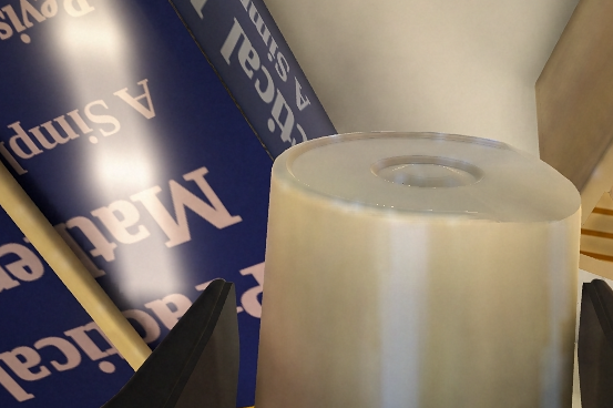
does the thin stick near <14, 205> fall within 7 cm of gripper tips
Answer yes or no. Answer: no
